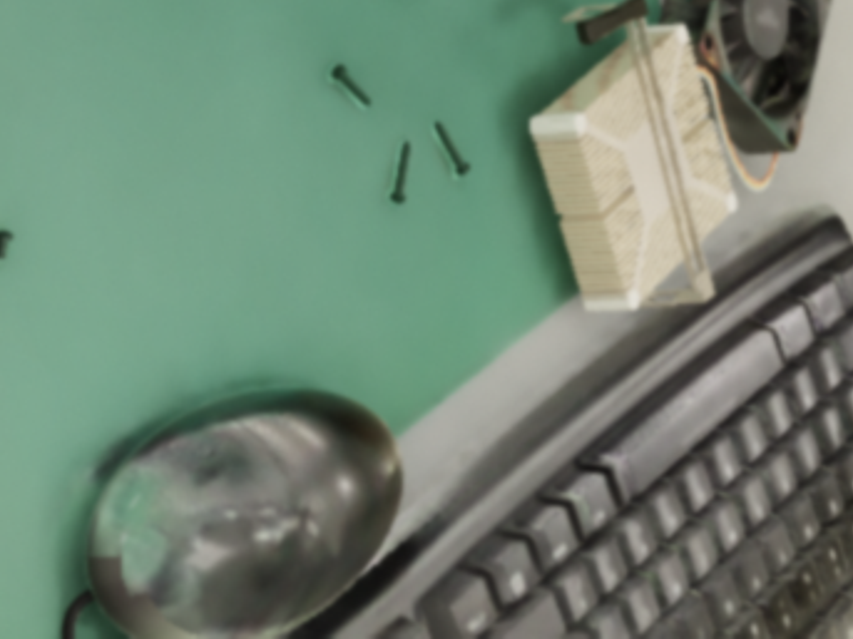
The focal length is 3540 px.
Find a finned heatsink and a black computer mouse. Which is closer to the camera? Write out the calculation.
Finned heatsink: at (605, 229), depth ~ 113.4 cm
Black computer mouse: at (319, 471), depth ~ 98.8 cm
Comparison: 98.8 < 113.4
Answer: black computer mouse
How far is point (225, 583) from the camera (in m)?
0.952
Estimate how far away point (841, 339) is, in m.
1.252
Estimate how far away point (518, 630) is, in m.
1.066
